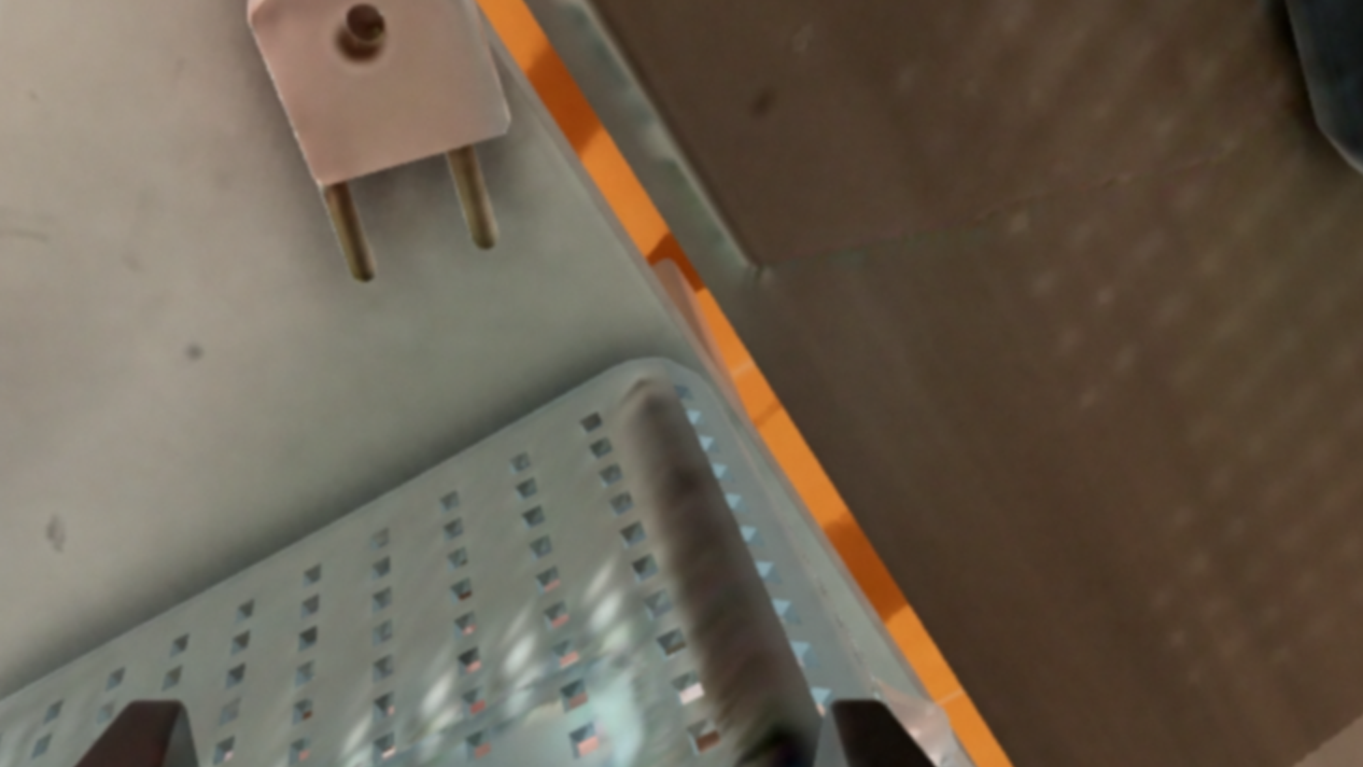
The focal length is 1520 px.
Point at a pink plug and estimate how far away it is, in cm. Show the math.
Pixel: (336, 1)
Edge pixels: (280, 97), (484, 32)
Size in pixels = √((484 - 280)² + (97 - 32)²) = 214 px
Physical size ≈ 2.9 cm
Distance from the camera = focal length × physical size / size in pixels = 1520 × 2.9 / 214 = 20.6 cm
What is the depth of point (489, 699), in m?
0.201
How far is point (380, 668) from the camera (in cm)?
22.4
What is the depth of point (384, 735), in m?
0.208
